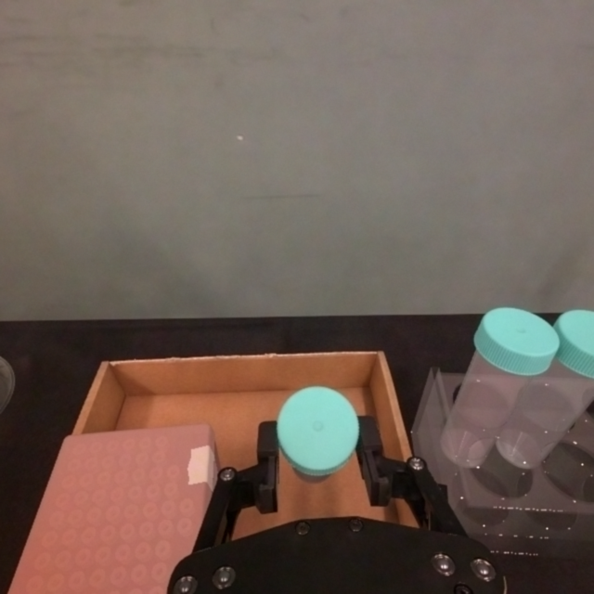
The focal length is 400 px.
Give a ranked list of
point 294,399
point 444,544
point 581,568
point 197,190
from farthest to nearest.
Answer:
point 197,190, point 581,568, point 294,399, point 444,544

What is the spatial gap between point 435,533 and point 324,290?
61.1cm

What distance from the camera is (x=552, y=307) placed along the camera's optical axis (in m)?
0.758

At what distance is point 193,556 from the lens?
0.115 metres

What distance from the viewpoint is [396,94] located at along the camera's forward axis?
19.66 inches

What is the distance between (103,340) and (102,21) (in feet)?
1.174

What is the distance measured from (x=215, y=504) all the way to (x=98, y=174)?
559 millimetres

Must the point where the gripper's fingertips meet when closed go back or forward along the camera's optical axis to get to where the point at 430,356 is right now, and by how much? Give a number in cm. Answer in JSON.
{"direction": "forward", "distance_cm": 16.1}

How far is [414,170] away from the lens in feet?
1.865

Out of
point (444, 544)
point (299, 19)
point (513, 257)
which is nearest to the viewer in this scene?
point (444, 544)

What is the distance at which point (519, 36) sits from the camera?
0.458 m

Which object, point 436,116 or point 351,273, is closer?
point 436,116

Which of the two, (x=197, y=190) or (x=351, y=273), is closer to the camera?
(x=197, y=190)

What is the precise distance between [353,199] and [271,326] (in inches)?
12.22

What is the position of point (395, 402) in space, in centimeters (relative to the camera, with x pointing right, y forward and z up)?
(6.3, 25.8, -6.8)

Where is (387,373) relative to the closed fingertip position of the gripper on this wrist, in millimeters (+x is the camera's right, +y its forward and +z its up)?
(53, 101, 10)

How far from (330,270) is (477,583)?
0.600 m

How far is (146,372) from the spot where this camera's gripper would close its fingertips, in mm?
170

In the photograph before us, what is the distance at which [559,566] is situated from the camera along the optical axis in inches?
8.82

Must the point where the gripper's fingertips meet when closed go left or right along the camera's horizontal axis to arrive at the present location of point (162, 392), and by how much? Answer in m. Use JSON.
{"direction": "left", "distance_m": 0.112}

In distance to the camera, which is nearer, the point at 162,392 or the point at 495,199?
the point at 162,392

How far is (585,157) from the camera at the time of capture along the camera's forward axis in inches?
21.91

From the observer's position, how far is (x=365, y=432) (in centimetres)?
16.4

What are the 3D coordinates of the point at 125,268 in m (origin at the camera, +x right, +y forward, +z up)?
(-0.293, 0.688, 0.048)

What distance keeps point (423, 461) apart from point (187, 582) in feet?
0.289

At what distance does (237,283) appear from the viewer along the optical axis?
71.3 centimetres

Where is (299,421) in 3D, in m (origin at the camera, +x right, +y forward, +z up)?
(0.001, 0.167, -0.052)
